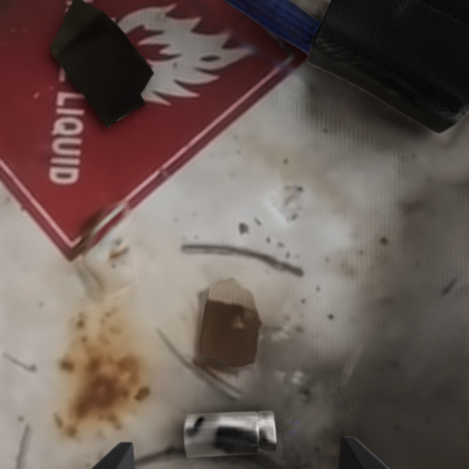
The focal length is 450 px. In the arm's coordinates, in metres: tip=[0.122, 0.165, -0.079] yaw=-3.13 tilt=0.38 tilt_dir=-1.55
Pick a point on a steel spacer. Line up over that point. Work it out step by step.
Steel spacer: pixel (214, 442)
Going straight down, the gripper lands at: (235, 443)
Offset right in the picture ≈ -0.006 m
Offset up in the picture ≈ 0.000 m
Picture right, in the arm's axes = (cos(yaw), sin(yaw)) = (cos(-3.13), sin(-3.13)) = (-1.000, -0.012)
Picture up, in the arm's axes = (-sin(yaw), cos(yaw)) = (0.012, -1.000)
Move = offset right * picture right + offset up * picture up = -0.006 * (-1.000, -0.012) + 0.000 * (0.012, -1.000) = (0.006, 0.000) m
Goal = tip + move = (0.122, 0.165) + (0.006, 0.000) = (0.128, 0.165) m
Distance to move = sqrt(0.006^2 + 0.000^2) = 0.006 m
Lined up already (within 0.02 m)? 0.006 < 0.02, so yes
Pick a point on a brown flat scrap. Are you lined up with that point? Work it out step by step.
Brown flat scrap: pixel (233, 308)
Going straight down, the gripper lands at: (235, 443)
Offset right in the picture ≈ -0.002 m
Offset up in the picture ≈ 0.034 m
Picture right, in the arm's axes = (cos(yaw), sin(yaw)) = (cos(-3.13), sin(-3.13)) = (-1.000, -0.012)
Picture up, in the arm's axes = (-sin(yaw), cos(yaw)) = (0.012, -1.000)
Move = offset right * picture right + offset up * picture up = -0.002 * (-1.000, -0.012) + 0.034 * (0.012, -1.000) = (0.002, -0.034) m
Goal = tip + move = (0.122, 0.165) + (0.002, -0.034) = (0.124, 0.131) m
Distance to move = sqrt(0.002^2 + (-0.034)^2) = 0.034 m
Lined up (within 0.02 m)? 0.034 >= 0.02, so no
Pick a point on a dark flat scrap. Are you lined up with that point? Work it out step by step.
Dark flat scrap: pixel (83, 61)
Going straight down, the gripper lands at: (235, 443)
Offset right in the picture ≈ -0.047 m
Offset up in the picture ≈ 0.107 m
Picture right, in the arm's axes = (cos(yaw), sin(yaw)) = (cos(-3.13), sin(-3.13)) = (-1.000, -0.012)
Picture up, in the arm's axes = (-sin(yaw), cos(yaw)) = (0.012, -1.000)
Move = offset right * picture right + offset up * picture up = -0.047 * (-1.000, -0.012) + 0.107 * (0.012, -1.000) = (0.048, -0.106) m
Goal = tip + move = (0.122, 0.165) + (0.048, -0.106) = (0.170, 0.059) m
Distance to move = sqrt(0.048^2 + (-0.106)^2) = 0.116 m
Lined up (within 0.02 m)? 0.116 >= 0.02, so no
